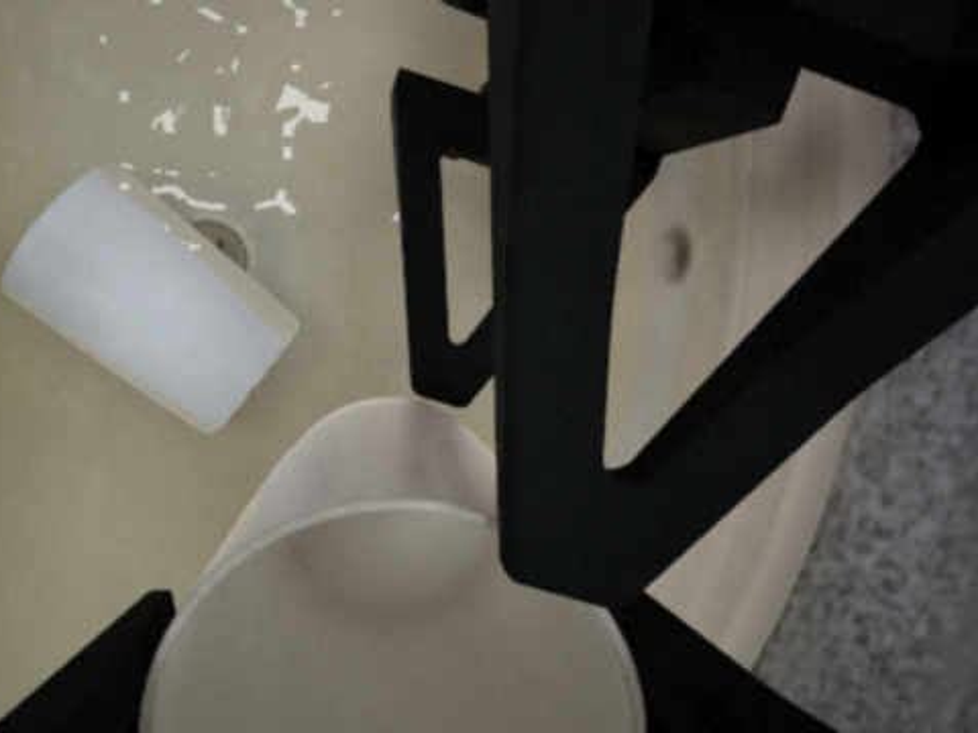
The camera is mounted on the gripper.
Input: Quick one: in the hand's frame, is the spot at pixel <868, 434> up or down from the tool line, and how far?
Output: Down: 51 millimetres.
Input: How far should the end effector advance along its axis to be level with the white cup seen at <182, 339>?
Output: Approximately 155 millimetres.
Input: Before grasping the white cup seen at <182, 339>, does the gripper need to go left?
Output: Yes.
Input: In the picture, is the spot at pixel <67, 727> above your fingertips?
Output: No.
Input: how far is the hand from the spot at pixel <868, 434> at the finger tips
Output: Approximately 213 millimetres.
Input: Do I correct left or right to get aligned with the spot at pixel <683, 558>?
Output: Right.
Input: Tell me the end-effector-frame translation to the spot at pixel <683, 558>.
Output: Right: 103 millimetres, down: 90 millimetres, forward: 108 millimetres.
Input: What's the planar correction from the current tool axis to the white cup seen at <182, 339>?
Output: Left: 69 millimetres, down: 26 millimetres.
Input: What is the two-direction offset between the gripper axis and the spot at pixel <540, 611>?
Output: Right: 29 millimetres, down: 22 millimetres.
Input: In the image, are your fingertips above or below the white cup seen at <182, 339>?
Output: Below.
